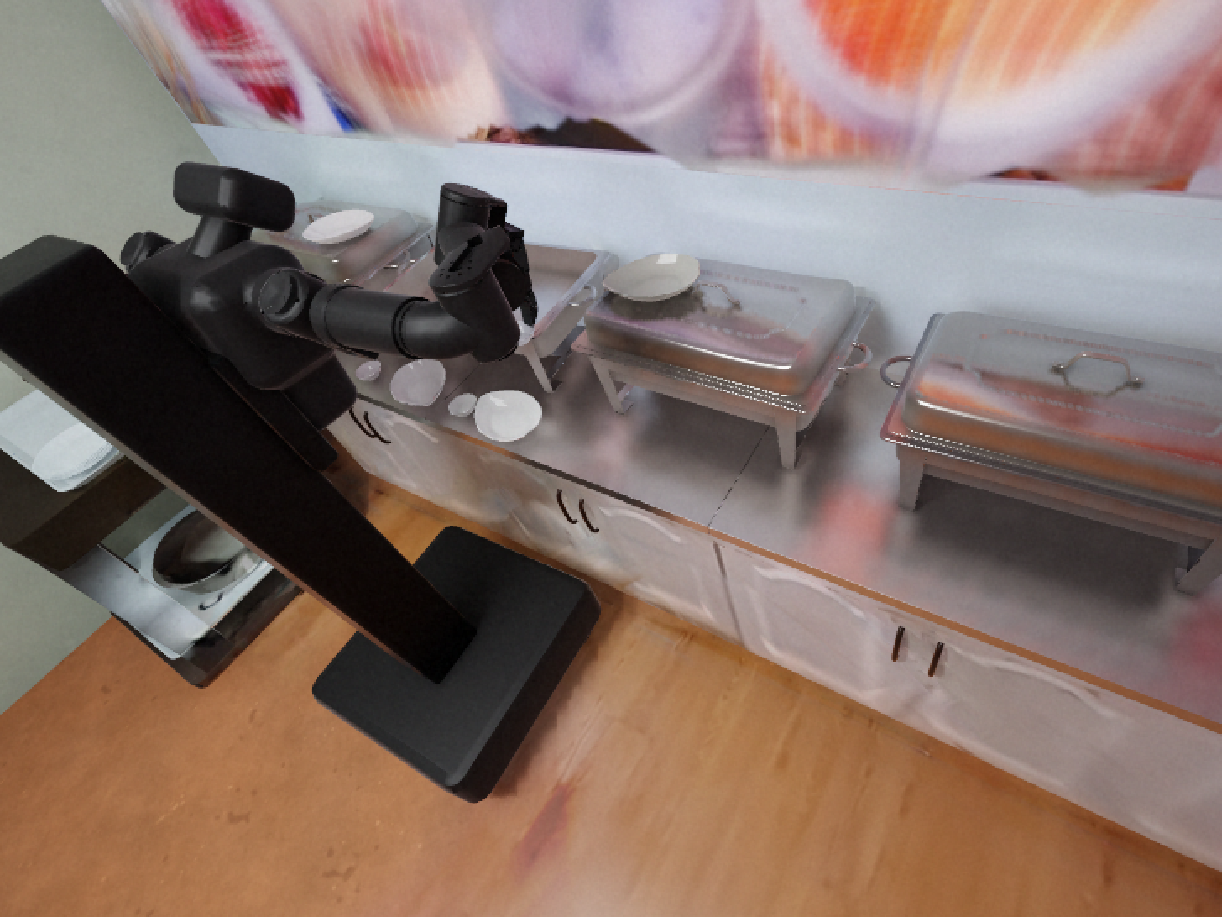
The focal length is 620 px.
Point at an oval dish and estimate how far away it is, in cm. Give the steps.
Pixel: (625, 279)
Opposite edges: (604, 277), (698, 277)
Size in pixels = 698 - 604 = 94 px
True size: about 19.3 cm
Distance from the camera = focal length * true size / size in pixels = 620 * 19.3 / 94 = 127.3 cm
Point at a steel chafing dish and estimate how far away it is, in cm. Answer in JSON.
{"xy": [786, 420], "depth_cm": 111.0}
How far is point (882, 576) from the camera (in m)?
1.043
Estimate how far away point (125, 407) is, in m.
0.869
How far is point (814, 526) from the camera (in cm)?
112.9
